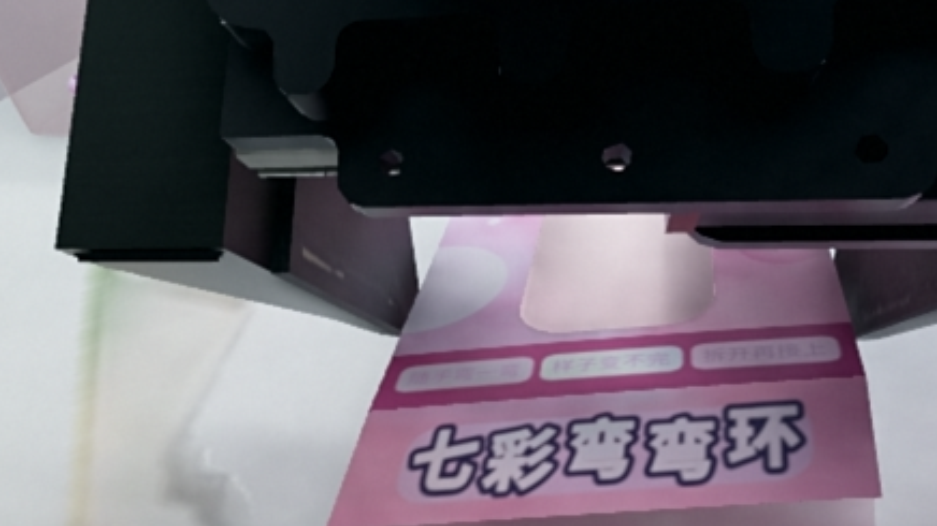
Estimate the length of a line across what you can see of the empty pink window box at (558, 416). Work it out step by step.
True span: about 7.6 cm
Endpoints: (361, 427), (870, 400)
Span in pixels = sqrt((870 - 361)^2 + (427 - 400)^2) = 510 px
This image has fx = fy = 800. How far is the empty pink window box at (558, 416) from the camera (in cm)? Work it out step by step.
Depth = focal length * true span / span in pixels = 800 * 7.6 / 510 = 11.9 cm
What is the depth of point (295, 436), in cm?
24.3
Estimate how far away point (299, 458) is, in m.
0.236
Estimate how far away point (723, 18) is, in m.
0.067
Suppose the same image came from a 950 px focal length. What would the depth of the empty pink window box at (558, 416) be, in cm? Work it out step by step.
Depth = focal length * true span / span in pixels = 950 * 7.6 / 510 = 14.2 cm
